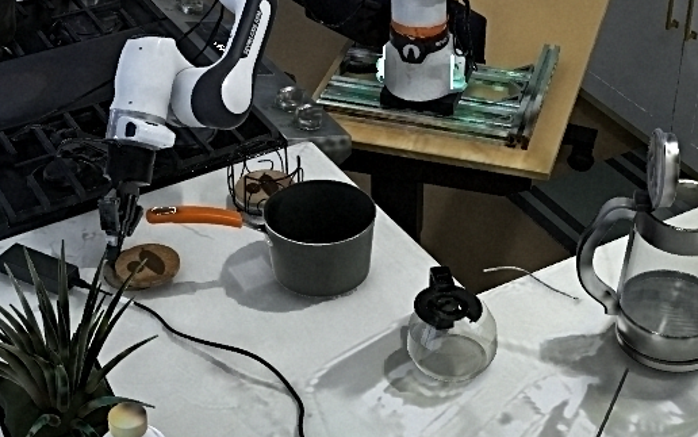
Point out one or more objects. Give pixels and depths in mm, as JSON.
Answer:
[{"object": "green plant", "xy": [57, 375], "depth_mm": 1534}, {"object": "dark pot", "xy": [333, 233], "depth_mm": 2131}, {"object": "black stove grate", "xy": [156, 14], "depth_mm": 2711}]

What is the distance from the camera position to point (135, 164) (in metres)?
2.07

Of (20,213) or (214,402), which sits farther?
(20,213)

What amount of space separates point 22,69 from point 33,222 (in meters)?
0.47

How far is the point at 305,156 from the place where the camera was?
233.6 cm

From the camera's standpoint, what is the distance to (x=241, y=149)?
232.7 cm

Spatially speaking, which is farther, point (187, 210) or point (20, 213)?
point (20, 213)

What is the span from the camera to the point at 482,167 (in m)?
2.69

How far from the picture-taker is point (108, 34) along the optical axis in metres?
2.65

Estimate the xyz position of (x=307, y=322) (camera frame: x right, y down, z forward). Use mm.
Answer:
(-61, 153, 1982)

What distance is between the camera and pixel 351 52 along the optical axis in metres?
2.97

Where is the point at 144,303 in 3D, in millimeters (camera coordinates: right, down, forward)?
(-309, 128, 2023)

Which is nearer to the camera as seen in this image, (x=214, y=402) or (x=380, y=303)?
(x=214, y=402)

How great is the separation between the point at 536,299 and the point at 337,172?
1.489ft

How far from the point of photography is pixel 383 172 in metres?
2.78

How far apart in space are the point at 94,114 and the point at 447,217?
1.50 metres

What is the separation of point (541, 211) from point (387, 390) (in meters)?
1.94

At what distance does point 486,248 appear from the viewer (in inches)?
142.04
